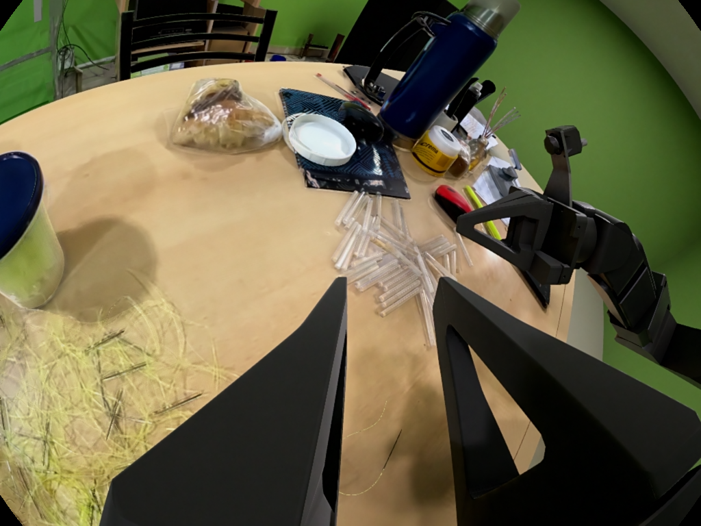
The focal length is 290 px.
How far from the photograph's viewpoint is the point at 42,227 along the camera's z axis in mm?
127

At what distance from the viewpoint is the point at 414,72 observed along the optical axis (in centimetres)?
40.0

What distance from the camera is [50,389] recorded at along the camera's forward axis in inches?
4.96

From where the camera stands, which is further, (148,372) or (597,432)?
(148,372)

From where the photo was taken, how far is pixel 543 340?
4.3cm

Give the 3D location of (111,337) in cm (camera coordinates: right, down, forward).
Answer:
(-19.5, 6.1, 17.4)

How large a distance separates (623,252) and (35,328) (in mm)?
561

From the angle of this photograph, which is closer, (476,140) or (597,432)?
(597,432)

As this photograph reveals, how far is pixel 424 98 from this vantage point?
41.6cm

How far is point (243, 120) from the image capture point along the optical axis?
319 millimetres

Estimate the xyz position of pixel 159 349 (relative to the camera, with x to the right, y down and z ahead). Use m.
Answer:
(-0.157, 0.071, 0.194)

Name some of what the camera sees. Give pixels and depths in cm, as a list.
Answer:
- blue thermos (426,102): 42.1 cm
- shallow white disc (324,146): 39.4 cm

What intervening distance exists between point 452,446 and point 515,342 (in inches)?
1.72

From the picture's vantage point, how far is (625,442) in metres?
0.017

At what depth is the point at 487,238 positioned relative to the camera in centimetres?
23.4

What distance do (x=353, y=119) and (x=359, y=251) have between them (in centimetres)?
23.6

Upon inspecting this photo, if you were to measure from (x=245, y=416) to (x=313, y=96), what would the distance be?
1.766 ft

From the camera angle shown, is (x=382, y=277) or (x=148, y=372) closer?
(x=148, y=372)
